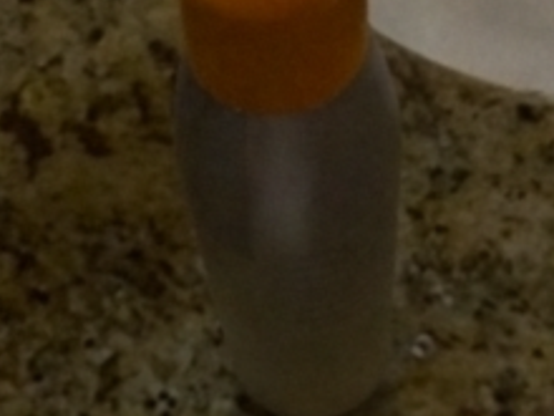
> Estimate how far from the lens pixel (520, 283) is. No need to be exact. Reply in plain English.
15 inches from the camera.
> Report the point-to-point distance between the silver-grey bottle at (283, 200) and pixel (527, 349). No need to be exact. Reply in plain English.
My estimate is 7 inches.
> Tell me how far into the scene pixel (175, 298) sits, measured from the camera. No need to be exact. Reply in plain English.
It's 16 inches away.
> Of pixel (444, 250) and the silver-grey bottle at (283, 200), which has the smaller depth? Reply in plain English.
The silver-grey bottle at (283, 200), by the look of it.
